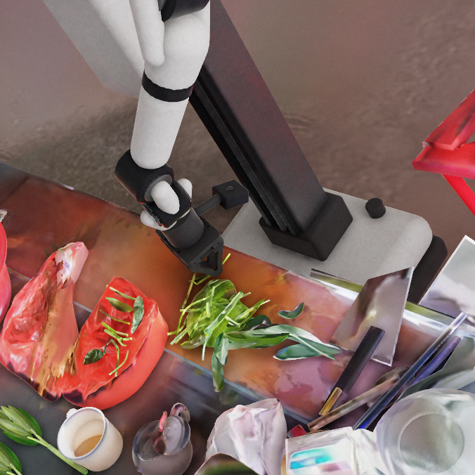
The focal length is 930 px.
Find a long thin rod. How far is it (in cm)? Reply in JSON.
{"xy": [417, 363], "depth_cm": 119.5}
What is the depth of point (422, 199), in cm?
228.6
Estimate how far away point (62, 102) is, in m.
3.230
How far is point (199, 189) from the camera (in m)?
2.655
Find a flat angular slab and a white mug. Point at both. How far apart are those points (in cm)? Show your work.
Flat angular slab: pixel (379, 307), depth ≈ 128.9 cm
White mug: pixel (93, 444), depth ≈ 132.1 cm
Offset in the image plane ≈ 44.3 cm
Depth offset = 132.1 - 128.9 = 3.2 cm
Straight-line distance = √(offset in the image plane² + depth offset²) = √(44.3² + 3.2²) = 44.4 cm
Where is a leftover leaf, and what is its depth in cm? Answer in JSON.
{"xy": [95, 357], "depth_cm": 141.3}
